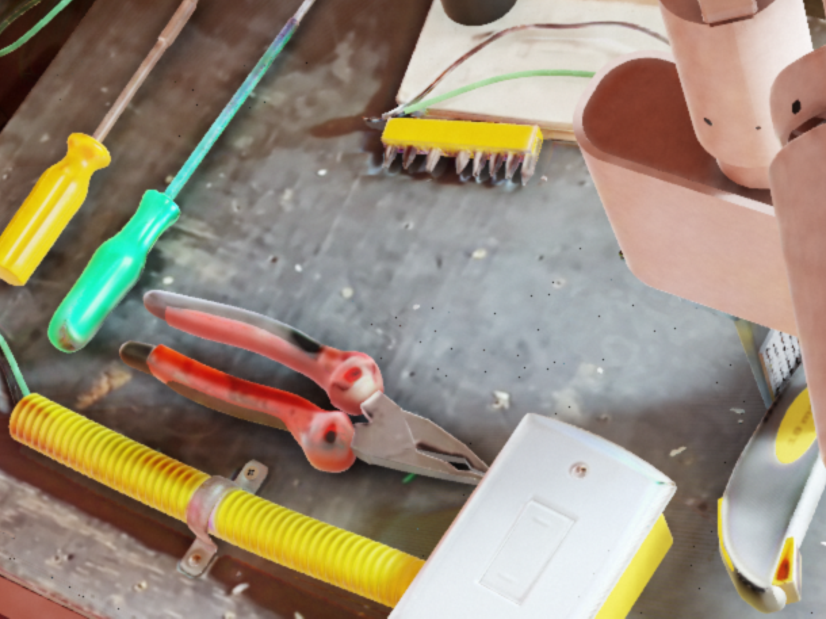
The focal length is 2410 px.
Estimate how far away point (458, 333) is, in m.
1.126
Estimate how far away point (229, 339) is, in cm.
112.9
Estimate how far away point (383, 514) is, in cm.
108.5
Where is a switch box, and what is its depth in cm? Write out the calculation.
Position in the image: (610, 550)
Edges: (464, 505), (626, 613)
Apparent size = √((626 - 464)² + (613 - 505)²) = 195 px
Physical size ≈ 8.3 cm
Distance from the camera = focal length × physical size / apparent size = 2410 × 8.3 / 195 = 102.6 cm
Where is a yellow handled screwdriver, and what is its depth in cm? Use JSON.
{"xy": [50, 209], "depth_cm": 120.7}
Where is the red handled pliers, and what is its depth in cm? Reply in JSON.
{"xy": [378, 439], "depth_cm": 108.9}
